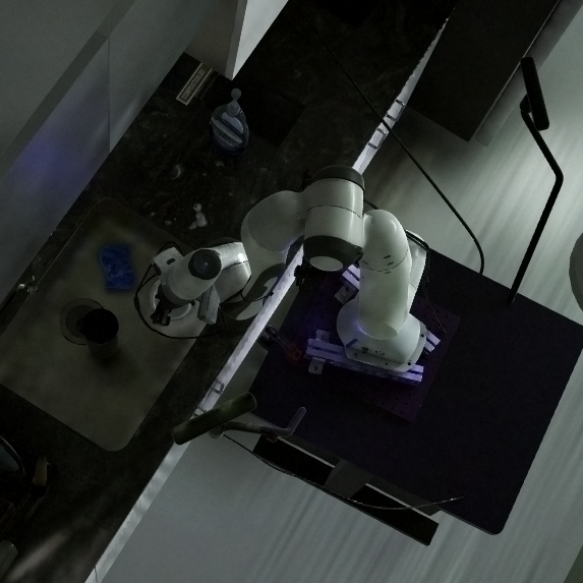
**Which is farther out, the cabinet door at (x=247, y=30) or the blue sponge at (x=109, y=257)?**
The blue sponge

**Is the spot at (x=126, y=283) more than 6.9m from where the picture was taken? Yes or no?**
No

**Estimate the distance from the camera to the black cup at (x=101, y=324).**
Approximately 3.10m

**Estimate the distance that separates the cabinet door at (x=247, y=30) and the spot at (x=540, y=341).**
Approximately 1.19m

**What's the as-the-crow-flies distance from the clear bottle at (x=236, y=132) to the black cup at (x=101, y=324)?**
Approximately 0.55m

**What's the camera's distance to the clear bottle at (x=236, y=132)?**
Approximately 3.11m

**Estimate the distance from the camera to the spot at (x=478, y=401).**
Approximately 3.27m

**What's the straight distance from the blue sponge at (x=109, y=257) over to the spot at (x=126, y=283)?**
Approximately 0.08m

